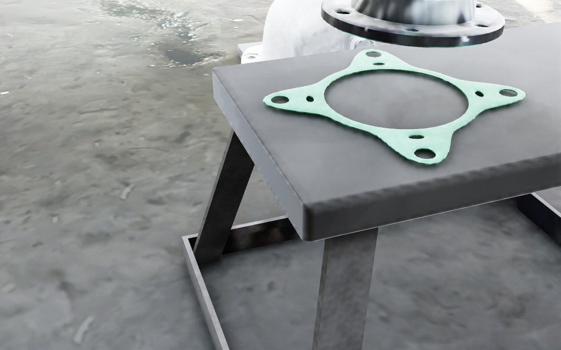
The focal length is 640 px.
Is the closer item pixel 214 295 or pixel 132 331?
pixel 132 331

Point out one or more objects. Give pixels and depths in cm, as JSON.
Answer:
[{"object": "green gasket", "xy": [399, 137], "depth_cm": 22.7}]

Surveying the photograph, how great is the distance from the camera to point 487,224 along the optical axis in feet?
1.388

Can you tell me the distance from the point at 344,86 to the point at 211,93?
346 mm

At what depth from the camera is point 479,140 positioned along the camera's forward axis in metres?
0.229

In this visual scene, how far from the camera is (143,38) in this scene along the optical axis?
0.731 metres

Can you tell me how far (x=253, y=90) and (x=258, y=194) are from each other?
0.194 meters

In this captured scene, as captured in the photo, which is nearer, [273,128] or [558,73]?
[273,128]

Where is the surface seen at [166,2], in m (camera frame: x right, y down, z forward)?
(-0.152, -0.231, 0.850)

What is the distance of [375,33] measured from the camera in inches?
8.69

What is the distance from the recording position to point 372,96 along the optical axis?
10.28 inches

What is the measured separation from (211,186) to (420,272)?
16.5cm

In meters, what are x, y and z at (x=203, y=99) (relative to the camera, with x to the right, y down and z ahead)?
(-0.071, -0.070, 0.590)

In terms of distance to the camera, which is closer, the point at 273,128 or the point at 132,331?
the point at 273,128

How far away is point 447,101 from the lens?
0.257 metres

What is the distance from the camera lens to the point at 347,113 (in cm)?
24.8

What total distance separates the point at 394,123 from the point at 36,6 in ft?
2.378

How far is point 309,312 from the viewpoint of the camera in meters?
0.353
